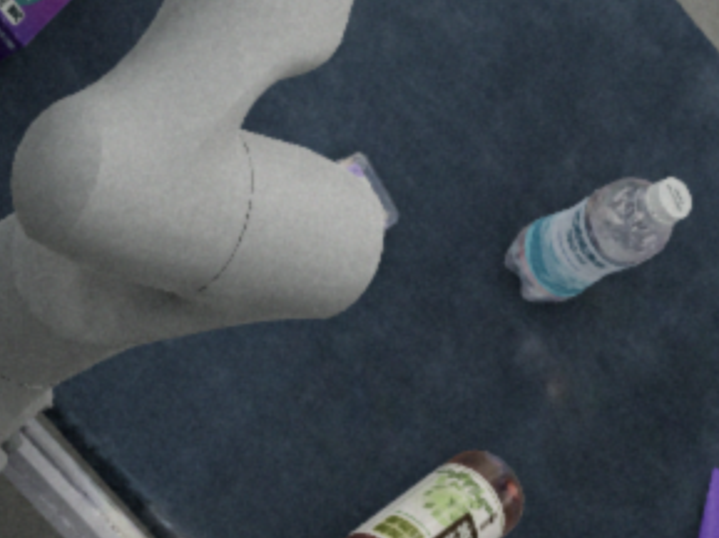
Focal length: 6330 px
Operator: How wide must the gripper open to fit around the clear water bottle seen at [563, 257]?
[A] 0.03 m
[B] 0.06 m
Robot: B
